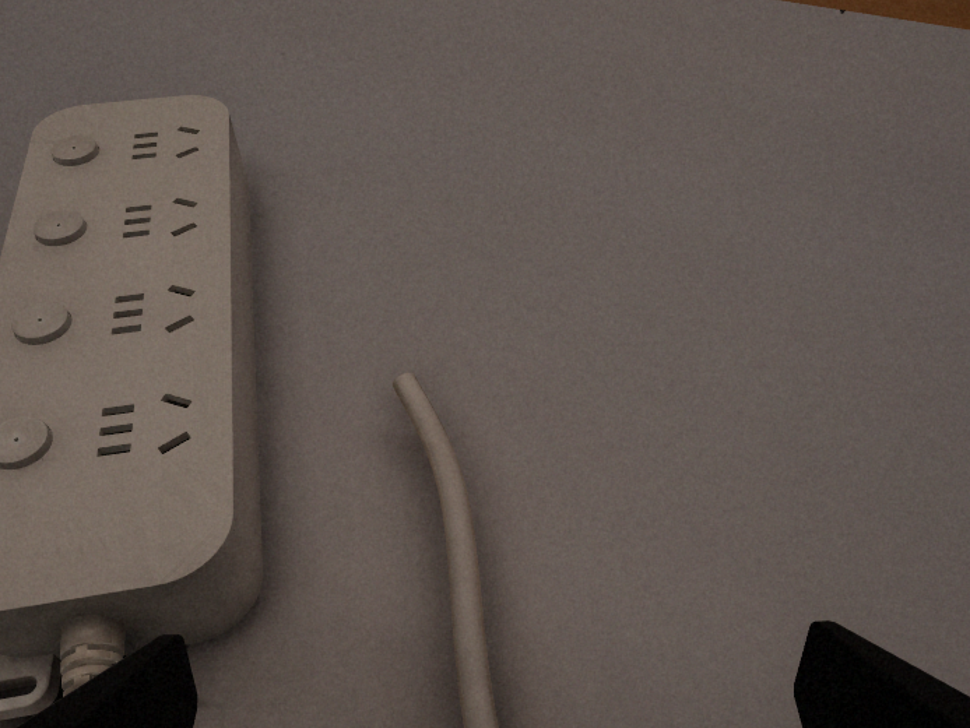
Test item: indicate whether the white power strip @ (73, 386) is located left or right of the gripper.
left
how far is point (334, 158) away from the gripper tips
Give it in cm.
25.9
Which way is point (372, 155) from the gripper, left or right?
left
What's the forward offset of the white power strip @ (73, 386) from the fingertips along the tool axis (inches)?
3.9
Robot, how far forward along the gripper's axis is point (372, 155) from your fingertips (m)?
0.252
